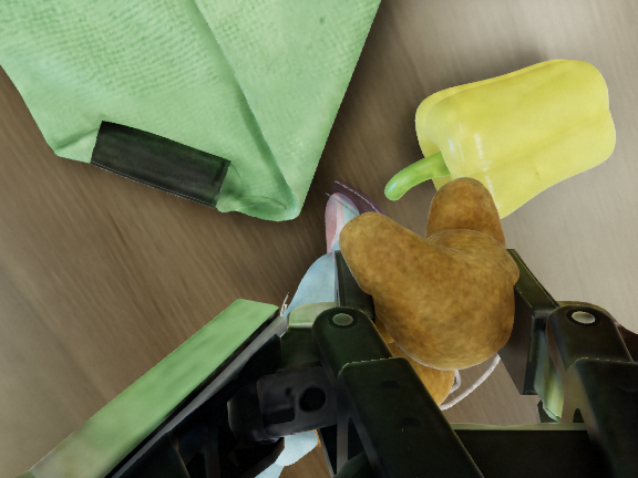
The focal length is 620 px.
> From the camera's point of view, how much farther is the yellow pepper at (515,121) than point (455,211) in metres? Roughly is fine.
0.03
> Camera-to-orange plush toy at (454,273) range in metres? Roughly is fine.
0.14
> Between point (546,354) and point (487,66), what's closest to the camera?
point (546,354)
